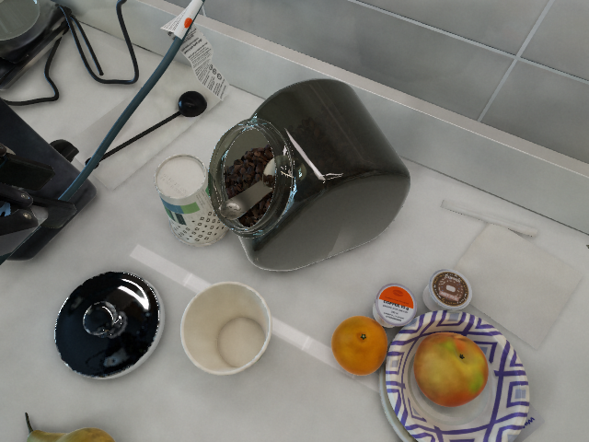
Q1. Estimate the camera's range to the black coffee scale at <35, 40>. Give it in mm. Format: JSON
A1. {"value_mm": 671}

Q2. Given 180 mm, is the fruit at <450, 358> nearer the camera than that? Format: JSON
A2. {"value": false}

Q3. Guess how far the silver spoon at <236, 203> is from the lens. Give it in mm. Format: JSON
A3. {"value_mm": 446}

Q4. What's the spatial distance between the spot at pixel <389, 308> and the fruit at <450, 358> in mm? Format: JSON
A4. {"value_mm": 80}

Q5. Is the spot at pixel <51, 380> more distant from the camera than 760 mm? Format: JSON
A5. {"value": false}

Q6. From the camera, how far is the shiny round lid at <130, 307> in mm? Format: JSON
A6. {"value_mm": 497}

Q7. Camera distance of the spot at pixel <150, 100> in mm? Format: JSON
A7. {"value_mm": 651}

